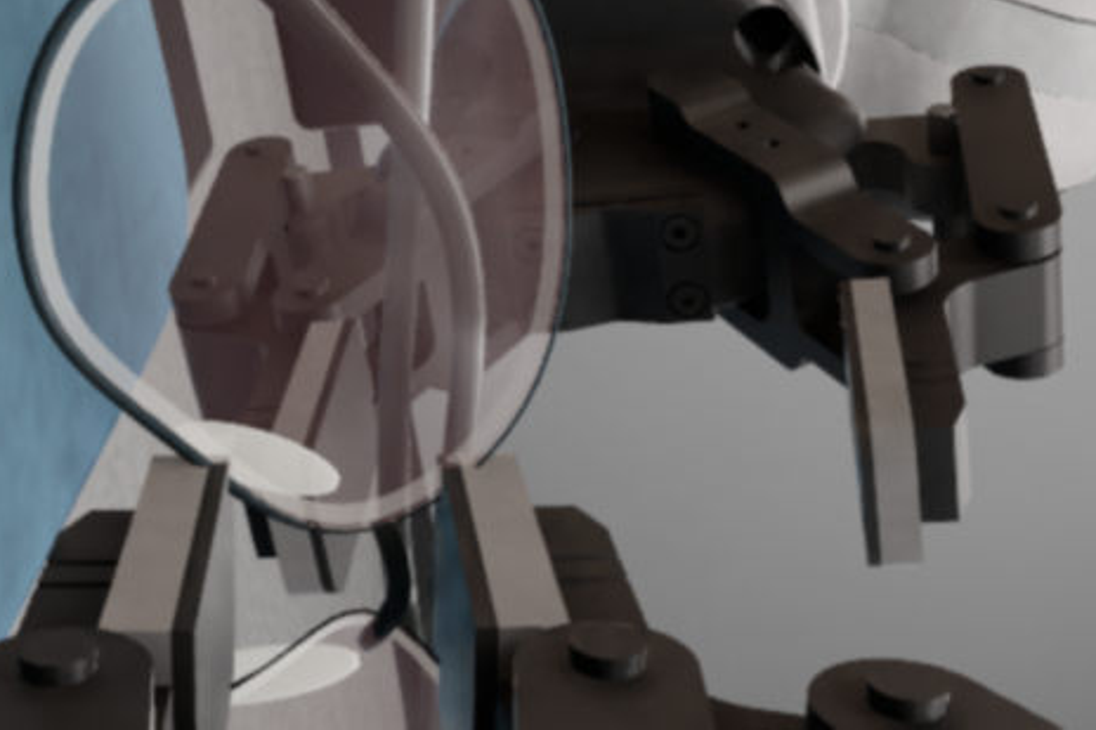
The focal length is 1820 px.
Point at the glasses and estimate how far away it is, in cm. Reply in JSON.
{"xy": [379, 90], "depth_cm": 14.8}
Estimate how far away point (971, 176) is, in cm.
26.9
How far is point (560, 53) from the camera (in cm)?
32.8
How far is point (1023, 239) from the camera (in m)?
0.252
